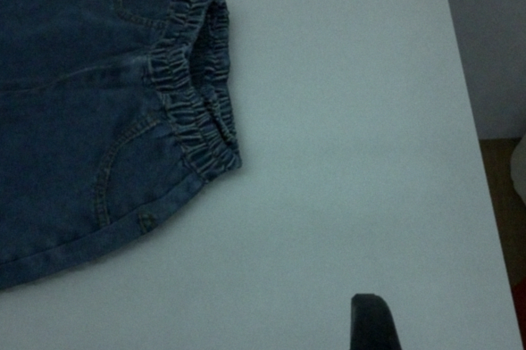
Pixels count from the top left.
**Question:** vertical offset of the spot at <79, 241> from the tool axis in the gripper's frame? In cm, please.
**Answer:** It's 11.6 cm down in the gripper's frame.

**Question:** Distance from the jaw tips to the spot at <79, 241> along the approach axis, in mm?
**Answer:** Approximately 295 mm.

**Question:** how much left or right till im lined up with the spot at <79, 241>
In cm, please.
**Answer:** Approximately 21.7 cm left.

